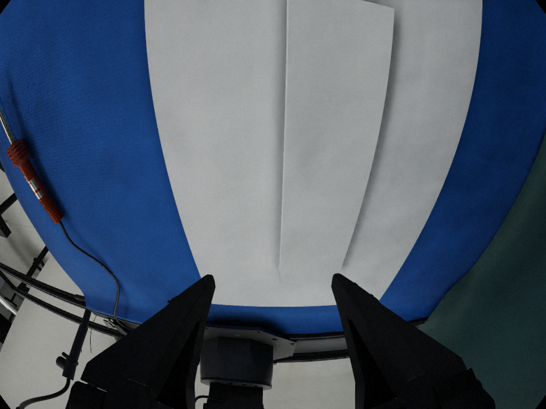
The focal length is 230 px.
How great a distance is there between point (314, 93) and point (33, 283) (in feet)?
2.41

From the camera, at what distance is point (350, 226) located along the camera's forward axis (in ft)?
0.53

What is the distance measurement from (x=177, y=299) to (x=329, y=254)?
0.413ft

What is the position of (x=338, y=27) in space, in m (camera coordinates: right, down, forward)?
(0.032, -0.086, 0.085)

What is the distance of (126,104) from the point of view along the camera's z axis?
136 millimetres

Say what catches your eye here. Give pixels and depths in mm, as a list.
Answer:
- white block (337,142): 123 mm
- red soldering iron (27,170): 145 mm
- black cord (118,297): 291 mm

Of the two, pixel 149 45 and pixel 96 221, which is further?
pixel 96 221

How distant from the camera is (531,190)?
0.516 ft

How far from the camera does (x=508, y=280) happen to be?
0.19 m

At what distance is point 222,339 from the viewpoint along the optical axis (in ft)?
1.04

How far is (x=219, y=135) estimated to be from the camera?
0.449ft

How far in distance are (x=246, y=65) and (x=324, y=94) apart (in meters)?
0.05

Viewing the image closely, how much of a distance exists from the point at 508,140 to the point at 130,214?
0.40 meters

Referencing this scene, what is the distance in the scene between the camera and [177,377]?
7.5cm

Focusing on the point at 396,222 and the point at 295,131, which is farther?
the point at 396,222

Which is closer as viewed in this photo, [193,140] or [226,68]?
[226,68]

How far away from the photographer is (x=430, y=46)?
0.10 meters

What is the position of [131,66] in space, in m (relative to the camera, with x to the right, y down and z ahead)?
(-0.100, -0.097, 0.119)
